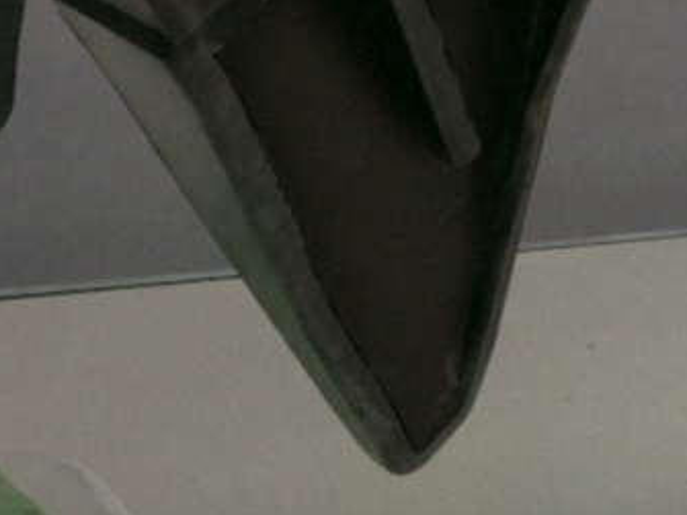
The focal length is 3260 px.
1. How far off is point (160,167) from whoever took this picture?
26.5 inches.
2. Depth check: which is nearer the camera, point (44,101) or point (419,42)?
It's point (419,42).
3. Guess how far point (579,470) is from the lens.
That's 21.9 inches.
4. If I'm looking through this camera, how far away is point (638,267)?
The depth is 24.1 inches.
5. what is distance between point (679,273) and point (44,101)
Approximately 5.4 inches.
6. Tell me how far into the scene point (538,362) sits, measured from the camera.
Point (538,362) sits about 23.0 inches away.
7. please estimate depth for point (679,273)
24.1 inches or so.
